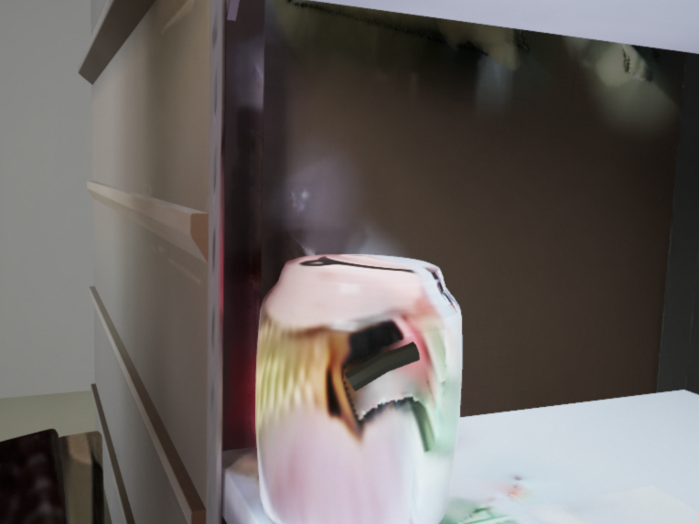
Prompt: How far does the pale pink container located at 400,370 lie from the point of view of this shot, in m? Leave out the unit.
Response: 0.351

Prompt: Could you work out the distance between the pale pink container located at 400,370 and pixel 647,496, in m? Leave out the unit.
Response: 0.196

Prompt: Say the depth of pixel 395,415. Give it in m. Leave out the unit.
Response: 0.353

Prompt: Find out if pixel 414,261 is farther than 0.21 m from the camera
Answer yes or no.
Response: Yes.

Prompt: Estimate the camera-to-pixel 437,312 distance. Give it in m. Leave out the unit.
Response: 0.365

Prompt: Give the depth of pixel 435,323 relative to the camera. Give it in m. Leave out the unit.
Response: 0.361

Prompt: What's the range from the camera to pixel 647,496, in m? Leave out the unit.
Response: 0.432

